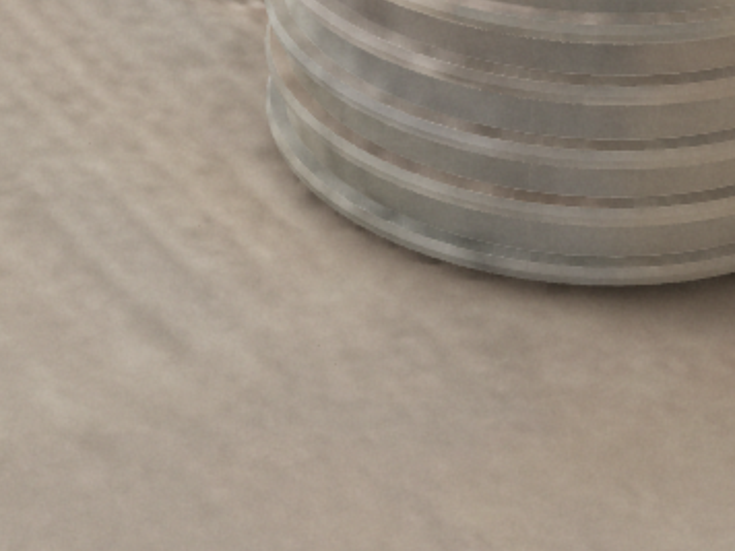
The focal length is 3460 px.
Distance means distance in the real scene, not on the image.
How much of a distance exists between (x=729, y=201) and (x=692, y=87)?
0.016m

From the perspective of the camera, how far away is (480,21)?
370 mm

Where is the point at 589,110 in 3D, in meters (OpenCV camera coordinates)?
(0.024, -0.018, 0.376)

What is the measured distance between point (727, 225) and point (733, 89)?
1.9 cm

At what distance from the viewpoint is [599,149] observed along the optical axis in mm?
377

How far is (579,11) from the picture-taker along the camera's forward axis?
36.9 centimetres

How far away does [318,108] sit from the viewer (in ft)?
1.297

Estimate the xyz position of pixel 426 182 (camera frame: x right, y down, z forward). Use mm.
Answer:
(7, -10, 384)

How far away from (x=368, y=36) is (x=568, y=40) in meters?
0.024

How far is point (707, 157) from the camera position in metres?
0.379

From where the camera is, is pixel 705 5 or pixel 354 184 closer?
pixel 705 5

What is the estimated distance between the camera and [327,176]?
0.398m

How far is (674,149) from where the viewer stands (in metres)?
0.378

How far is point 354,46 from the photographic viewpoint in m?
0.386

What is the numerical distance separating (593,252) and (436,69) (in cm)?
2.9

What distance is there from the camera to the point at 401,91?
0.383 m

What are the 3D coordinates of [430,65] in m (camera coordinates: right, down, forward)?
(0.007, -0.023, 0.376)
